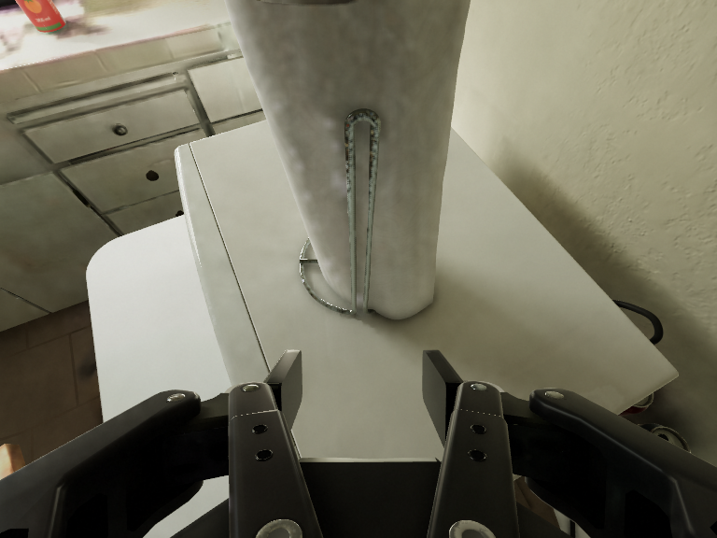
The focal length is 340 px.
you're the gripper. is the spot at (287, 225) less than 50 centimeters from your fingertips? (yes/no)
Yes.
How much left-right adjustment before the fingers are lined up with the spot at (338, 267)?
Left 1.9 centimeters.
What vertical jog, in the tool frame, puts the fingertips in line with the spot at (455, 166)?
Up 15.0 centimeters.
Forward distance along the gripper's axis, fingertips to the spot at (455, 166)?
Around 32.8 centimeters.
